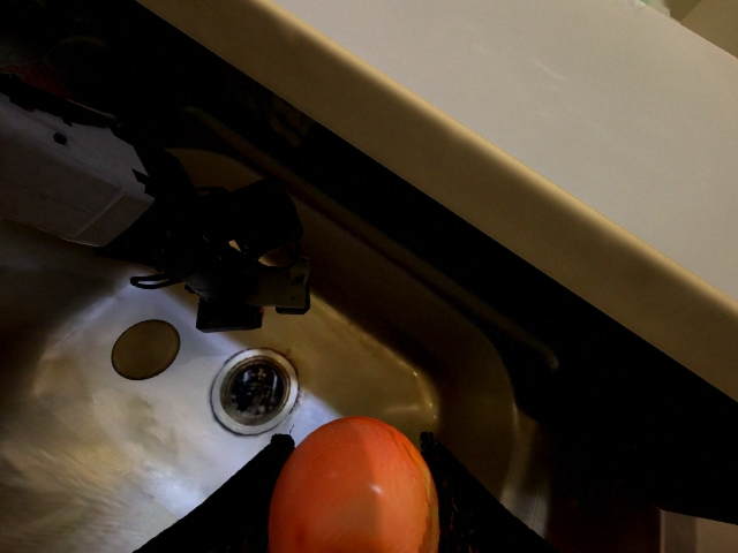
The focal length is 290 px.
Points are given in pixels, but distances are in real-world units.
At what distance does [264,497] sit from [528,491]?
1.014 ft

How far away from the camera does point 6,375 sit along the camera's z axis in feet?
1.077

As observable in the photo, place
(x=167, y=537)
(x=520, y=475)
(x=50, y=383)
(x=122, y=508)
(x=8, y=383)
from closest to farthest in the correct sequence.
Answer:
(x=167, y=537) → (x=520, y=475) → (x=122, y=508) → (x=8, y=383) → (x=50, y=383)

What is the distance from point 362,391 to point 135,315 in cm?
34.5

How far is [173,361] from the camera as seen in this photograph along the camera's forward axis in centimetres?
39.2

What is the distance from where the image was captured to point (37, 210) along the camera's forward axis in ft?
0.475

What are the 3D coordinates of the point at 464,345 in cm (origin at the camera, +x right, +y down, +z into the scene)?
(12.2, 8.8, 37.4)

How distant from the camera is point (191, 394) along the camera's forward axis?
39.2cm

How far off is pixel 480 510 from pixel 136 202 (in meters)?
0.209

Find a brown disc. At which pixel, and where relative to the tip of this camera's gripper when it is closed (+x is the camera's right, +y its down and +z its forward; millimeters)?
[152, 355], offset (-281, 51, 299)

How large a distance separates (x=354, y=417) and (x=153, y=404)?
0.424m

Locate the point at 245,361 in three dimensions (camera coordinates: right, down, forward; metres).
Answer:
(-0.182, 0.124, 0.429)

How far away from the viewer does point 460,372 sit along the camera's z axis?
40.1cm

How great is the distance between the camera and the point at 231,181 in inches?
15.82

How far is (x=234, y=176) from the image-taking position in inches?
15.48

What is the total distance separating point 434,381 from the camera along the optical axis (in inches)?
18.03

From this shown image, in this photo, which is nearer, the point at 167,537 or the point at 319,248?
the point at 167,537

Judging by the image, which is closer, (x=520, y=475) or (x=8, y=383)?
(x=520, y=475)
